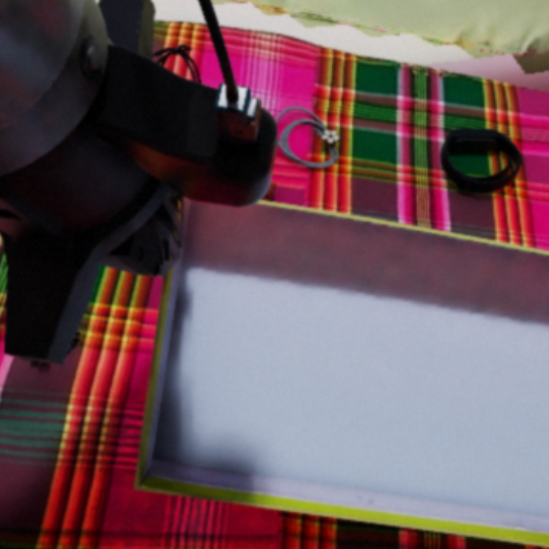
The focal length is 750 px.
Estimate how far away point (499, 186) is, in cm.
59.6
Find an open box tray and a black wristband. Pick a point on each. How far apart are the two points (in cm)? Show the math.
Open box tray: at (260, 311), depth: about 40.0 cm
Black wristband: at (499, 139), depth: about 61.8 cm
Gap across the image: about 20.7 cm
Depth gap = 61.8 - 40.0 = 21.8 cm
Straight-line distance = sqrt(gap across the image^2 + depth gap^2) = sqrt(20.7^2 + 21.8^2) = 30.1 cm
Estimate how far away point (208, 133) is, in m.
0.23
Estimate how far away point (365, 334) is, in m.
0.41
